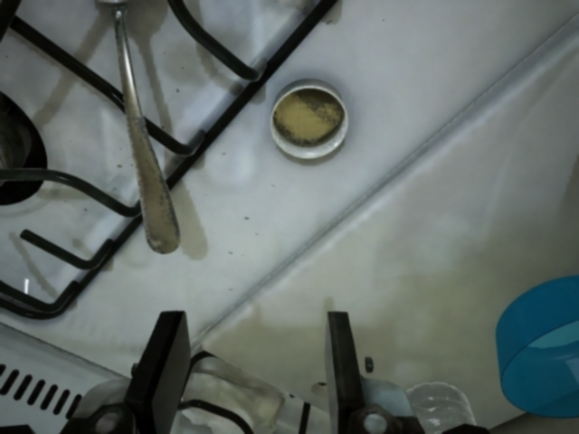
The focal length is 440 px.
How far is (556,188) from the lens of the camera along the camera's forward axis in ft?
0.893

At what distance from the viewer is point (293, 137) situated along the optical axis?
0.266 metres

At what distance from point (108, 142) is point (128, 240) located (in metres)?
0.069

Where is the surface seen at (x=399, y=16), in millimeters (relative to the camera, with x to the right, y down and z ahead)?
(56, -103, 228)

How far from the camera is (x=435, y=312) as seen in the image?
339mm

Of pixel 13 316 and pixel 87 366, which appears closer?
pixel 13 316

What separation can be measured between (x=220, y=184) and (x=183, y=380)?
0.550 feet

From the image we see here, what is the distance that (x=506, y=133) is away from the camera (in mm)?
250

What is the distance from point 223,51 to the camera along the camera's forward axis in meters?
0.210

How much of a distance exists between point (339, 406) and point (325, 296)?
22.4 centimetres

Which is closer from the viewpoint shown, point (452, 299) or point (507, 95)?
point (507, 95)

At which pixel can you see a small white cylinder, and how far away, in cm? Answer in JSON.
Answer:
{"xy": [313, 103], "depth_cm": 25.3}

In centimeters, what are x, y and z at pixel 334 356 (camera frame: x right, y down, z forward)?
(1.2, 3.7, 11.9)

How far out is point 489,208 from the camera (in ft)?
0.922

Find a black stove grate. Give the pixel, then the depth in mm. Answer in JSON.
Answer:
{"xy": [257, 70], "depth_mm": 224}

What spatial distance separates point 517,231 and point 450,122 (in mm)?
87

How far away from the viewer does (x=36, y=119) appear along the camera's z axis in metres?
0.285

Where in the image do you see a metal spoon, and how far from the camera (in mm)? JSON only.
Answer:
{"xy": [160, 241], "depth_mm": 247}

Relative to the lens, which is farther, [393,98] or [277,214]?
[277,214]

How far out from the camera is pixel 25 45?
0.852ft
